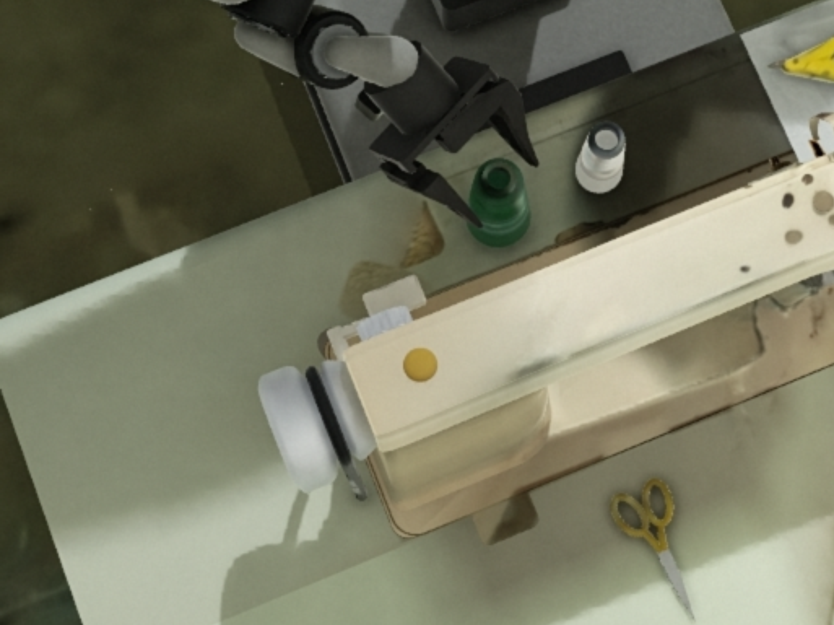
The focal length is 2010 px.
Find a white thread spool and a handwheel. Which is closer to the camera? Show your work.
White thread spool: at (590, 173), depth ≈ 163.8 cm
Handwheel: at (283, 410), depth ≈ 143.4 cm
Comparison: 143.4 < 163.8
Answer: handwheel
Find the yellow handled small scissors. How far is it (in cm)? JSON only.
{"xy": [660, 550], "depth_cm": 161.0}
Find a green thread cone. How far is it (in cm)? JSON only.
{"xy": [499, 184], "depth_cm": 159.5}
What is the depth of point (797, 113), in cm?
171.3
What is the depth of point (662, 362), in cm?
165.6
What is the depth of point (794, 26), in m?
1.735
